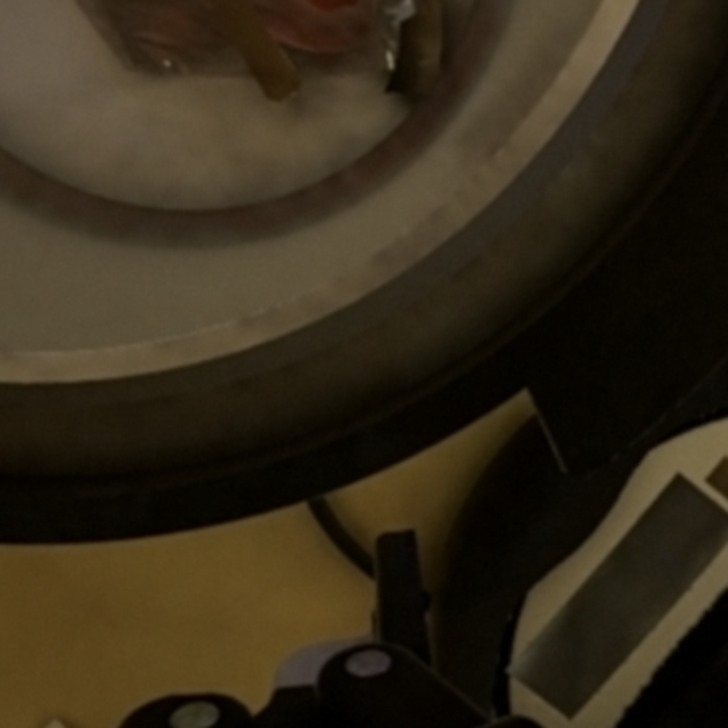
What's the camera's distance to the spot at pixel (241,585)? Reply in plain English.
About 42.8 cm.
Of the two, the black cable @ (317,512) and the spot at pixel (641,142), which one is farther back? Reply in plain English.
the black cable @ (317,512)
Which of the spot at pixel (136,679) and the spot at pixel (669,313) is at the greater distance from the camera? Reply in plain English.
The spot at pixel (136,679) is the more distant one.
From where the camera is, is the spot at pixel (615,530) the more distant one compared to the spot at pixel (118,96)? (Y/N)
Y
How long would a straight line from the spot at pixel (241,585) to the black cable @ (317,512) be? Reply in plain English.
It comes to 6.0 cm.
